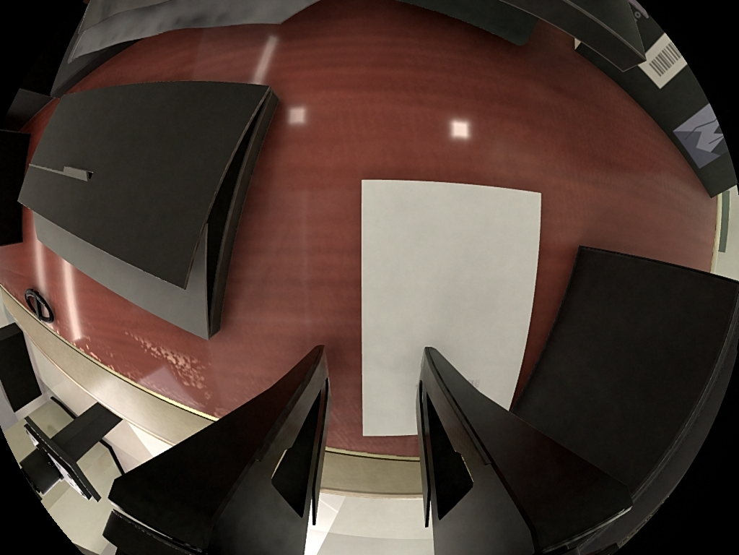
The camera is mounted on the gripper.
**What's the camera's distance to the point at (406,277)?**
10 centimeters from the camera.

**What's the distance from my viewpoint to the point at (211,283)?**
Its depth is about 10 centimeters.

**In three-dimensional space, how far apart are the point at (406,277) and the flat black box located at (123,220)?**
About 10 centimeters, straight-line.

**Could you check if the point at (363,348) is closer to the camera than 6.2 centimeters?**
nope

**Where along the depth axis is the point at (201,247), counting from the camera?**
That's 7 centimeters.

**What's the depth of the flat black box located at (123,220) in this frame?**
The camera is 7 centimeters from the flat black box located at (123,220).

